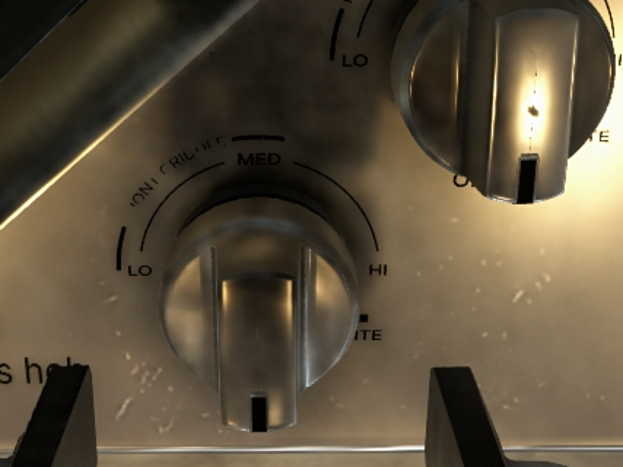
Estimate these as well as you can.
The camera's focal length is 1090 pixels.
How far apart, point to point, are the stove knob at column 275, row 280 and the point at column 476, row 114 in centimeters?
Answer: 4.9
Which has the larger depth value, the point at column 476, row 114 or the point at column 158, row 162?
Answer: point at column 158, row 162
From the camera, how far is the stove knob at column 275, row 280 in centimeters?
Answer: 20.6
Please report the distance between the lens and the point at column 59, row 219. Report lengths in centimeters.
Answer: 24.2
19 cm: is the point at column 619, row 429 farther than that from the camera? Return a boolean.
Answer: True
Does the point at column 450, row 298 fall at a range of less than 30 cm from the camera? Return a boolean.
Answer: True
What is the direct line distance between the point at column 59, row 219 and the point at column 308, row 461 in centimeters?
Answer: 9.1
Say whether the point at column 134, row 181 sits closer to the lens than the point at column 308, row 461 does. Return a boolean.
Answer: True
